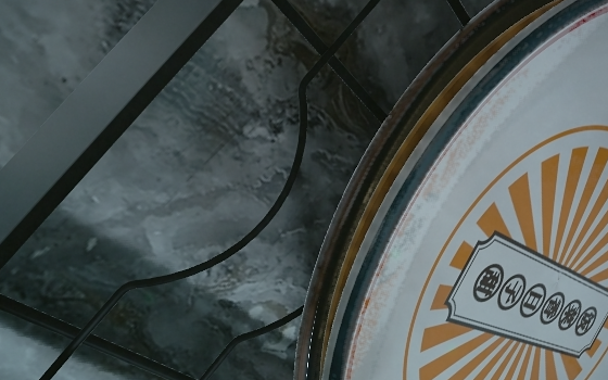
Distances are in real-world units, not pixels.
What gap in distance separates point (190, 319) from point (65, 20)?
0.307 ft

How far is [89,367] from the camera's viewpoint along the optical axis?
0.144 m

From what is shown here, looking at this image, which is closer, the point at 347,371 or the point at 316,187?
the point at 347,371

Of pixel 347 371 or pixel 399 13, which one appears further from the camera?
pixel 399 13

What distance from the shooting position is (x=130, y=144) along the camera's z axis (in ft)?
0.419

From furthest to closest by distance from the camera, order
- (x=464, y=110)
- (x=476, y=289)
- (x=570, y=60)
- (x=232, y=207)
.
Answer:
(x=232, y=207) → (x=476, y=289) → (x=570, y=60) → (x=464, y=110)

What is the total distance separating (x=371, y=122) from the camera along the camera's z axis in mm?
159

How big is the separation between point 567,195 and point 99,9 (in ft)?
0.438

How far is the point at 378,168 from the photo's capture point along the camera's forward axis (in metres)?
0.109

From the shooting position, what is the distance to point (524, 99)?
0.338ft

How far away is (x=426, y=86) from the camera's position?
10.7cm

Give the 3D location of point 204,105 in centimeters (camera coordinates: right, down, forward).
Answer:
(-2.8, -2.4, 13.3)

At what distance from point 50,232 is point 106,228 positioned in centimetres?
1.3

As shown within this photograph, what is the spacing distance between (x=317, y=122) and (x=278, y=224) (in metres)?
0.036

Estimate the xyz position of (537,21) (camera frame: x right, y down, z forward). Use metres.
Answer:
(0.045, -0.032, 0.087)

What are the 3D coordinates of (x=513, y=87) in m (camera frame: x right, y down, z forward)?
(0.043, -0.021, 0.094)

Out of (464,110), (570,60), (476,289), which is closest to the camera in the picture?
(464,110)

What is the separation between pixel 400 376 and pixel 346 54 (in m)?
0.094

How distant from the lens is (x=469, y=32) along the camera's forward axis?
0.108 m

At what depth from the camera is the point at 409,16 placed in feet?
0.497

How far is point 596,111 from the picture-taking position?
12.3 centimetres

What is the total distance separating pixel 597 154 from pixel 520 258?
0.124 feet
